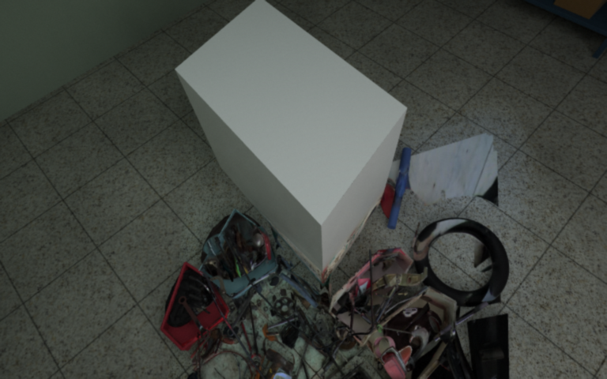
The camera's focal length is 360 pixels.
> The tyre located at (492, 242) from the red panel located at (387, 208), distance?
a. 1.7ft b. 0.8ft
a. 1.7ft
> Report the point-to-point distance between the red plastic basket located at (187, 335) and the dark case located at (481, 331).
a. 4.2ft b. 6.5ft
a. 4.2ft
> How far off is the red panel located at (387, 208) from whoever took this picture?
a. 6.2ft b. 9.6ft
a. 6.2ft
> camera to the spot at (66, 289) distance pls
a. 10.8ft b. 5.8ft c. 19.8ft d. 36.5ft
b. 5.8ft
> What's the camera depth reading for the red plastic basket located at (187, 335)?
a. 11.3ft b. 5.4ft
b. 5.4ft
